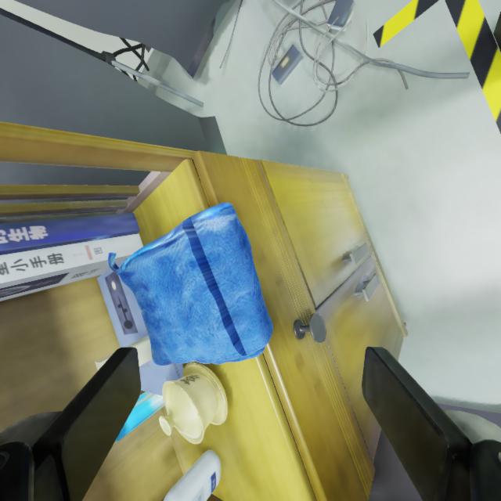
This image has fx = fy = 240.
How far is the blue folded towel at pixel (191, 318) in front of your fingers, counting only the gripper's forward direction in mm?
159 mm

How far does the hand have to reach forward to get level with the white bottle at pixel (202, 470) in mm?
222 mm

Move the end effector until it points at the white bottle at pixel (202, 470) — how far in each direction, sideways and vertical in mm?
Left 81 mm, then down 376 mm

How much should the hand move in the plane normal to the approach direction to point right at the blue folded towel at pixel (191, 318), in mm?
Left 68 mm, then down 69 mm

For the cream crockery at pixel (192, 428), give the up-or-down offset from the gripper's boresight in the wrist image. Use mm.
Down 237 mm

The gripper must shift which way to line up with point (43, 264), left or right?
Left

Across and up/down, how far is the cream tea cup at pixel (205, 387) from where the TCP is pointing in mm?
Left 66 mm, then down 201 mm

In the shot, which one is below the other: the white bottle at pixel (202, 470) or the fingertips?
The white bottle at pixel (202, 470)

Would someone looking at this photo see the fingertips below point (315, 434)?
No

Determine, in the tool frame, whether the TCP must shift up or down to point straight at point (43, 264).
Down

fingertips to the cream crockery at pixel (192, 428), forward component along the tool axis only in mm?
173 mm

